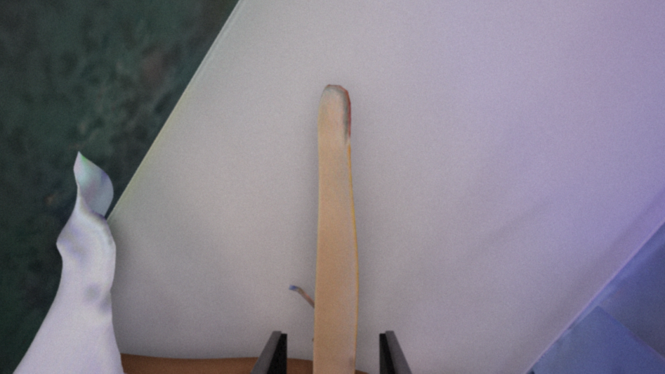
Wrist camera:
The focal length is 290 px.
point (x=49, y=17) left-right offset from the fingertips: left 17.8 cm
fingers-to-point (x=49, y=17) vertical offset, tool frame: up 18.5 cm
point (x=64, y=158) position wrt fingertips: left 18.3 cm, then up 9.8 cm, then forward 4.5 cm
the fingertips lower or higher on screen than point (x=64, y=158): lower
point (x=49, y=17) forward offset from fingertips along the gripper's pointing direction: 2.6 cm
